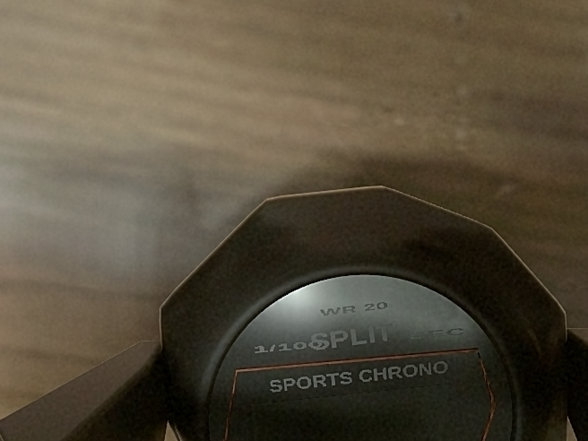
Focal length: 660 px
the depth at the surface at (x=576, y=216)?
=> 0.146 m
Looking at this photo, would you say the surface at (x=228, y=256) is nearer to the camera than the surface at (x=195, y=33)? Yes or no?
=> Yes
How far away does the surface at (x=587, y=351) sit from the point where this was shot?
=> 0.096 m
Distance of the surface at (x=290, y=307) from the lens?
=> 0.096 m
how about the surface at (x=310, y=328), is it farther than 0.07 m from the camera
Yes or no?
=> Yes
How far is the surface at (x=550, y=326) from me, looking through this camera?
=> 0.099 m
